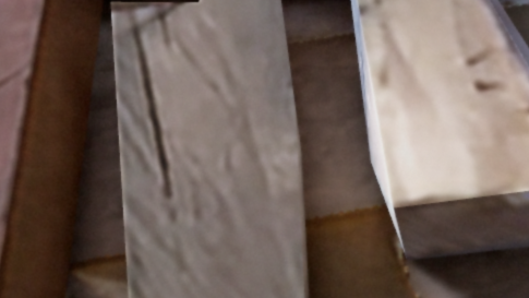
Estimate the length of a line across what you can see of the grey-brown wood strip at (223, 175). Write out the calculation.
Actual size ≈ 5.5 cm
Opposite edges: (122, 182), (302, 171)
Size in pixels = √((302 − 122)² + (182 − 171)²) = 180 px
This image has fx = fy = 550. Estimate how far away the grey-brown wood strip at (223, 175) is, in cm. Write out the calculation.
Distance from the camera = focal length × actual size ÷ size in pixels = 550 × 5.5 ÷ 180 = 16.8 cm
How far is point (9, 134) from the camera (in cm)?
16.9
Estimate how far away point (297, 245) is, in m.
0.164
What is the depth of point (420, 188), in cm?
15.9
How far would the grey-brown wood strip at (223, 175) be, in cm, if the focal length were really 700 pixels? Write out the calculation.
Distance from the camera = focal length × actual size ÷ size in pixels = 700 × 5.5 ÷ 180 = 21.4 cm
